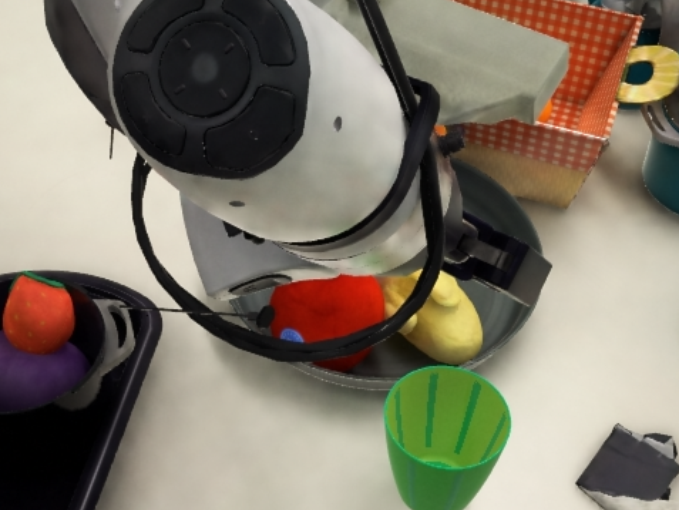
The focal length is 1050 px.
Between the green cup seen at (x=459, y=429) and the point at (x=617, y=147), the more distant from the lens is the point at (x=617, y=147).
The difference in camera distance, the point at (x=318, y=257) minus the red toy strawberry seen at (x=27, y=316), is -0.229 m.
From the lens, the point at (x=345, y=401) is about 0.756 m away.
